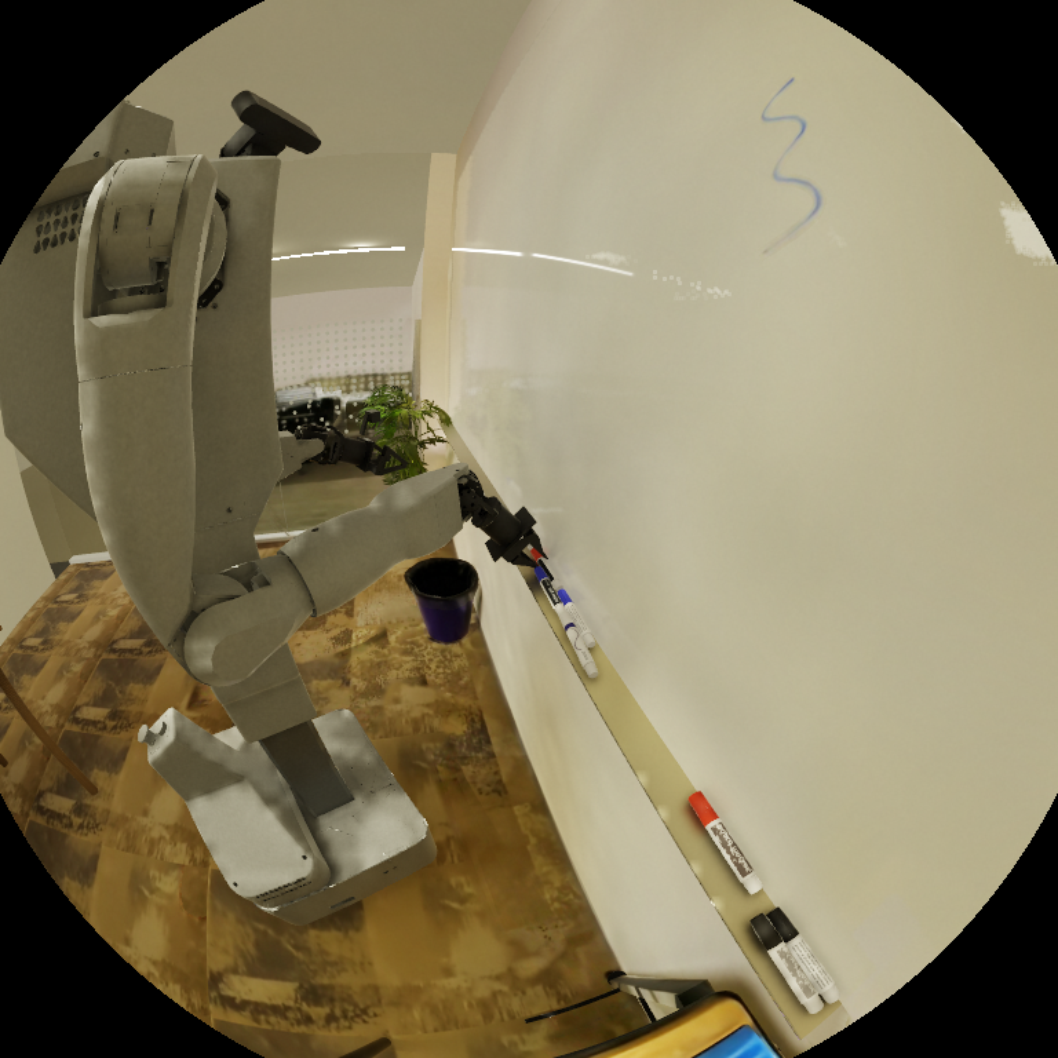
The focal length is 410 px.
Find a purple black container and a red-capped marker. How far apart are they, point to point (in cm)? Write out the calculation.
Purple black container: pixel (458, 579), depth ~ 182.4 cm
Red-capped marker: pixel (723, 839), depth ~ 29.5 cm
Gap in the image plane ~ 52.7 cm
Depth gap = 182.4 - 29.5 = 152.9 cm
Total distance = sqrt(gap in the image plane**2 + depth gap**2) = sqrt(52.7**2 + 152.9**2) = 161.7 cm
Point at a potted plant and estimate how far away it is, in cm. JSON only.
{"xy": [411, 453], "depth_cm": 197.6}
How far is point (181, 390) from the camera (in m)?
0.236
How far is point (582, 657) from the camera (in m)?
0.554
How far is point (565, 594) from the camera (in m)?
0.686
